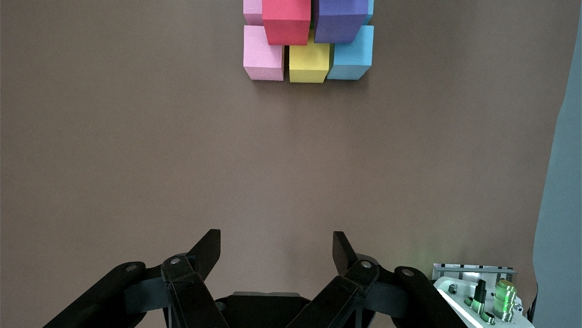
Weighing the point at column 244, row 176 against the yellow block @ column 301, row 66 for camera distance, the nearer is the yellow block @ column 301, row 66.
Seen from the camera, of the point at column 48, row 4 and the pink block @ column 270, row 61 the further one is the point at column 48, row 4.
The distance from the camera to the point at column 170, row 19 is 13.5 inches.
